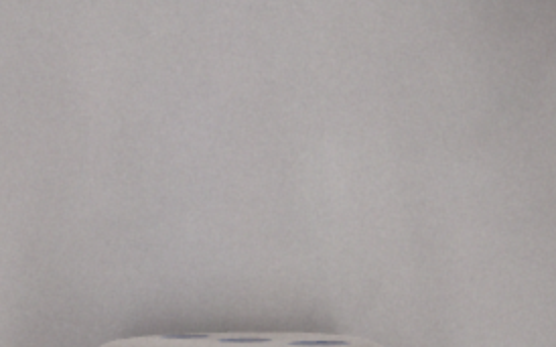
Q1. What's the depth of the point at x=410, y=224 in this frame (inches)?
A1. 7.1 inches

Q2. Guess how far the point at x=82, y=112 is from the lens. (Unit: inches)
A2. 6.9 inches

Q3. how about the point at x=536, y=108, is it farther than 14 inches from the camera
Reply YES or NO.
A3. NO

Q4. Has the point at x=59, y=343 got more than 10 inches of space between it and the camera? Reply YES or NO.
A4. NO

